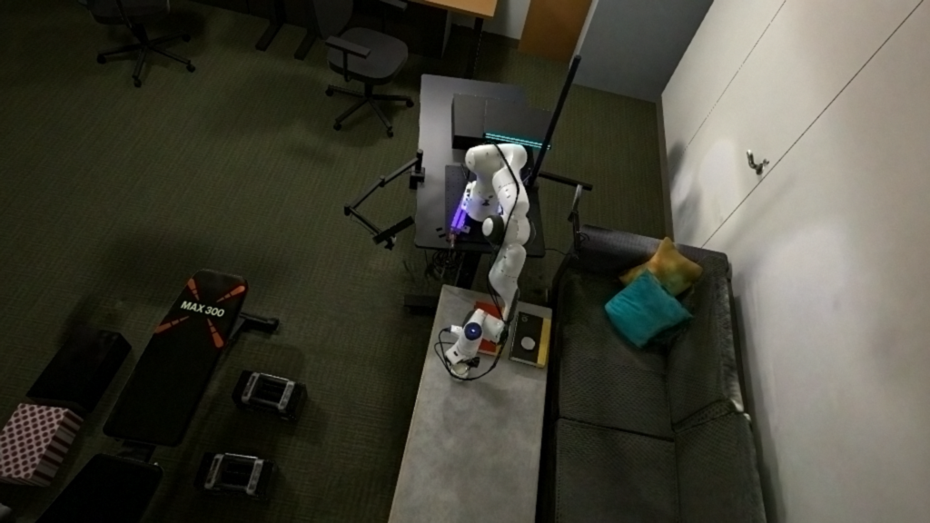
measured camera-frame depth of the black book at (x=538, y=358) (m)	2.4
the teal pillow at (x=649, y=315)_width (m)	0.3
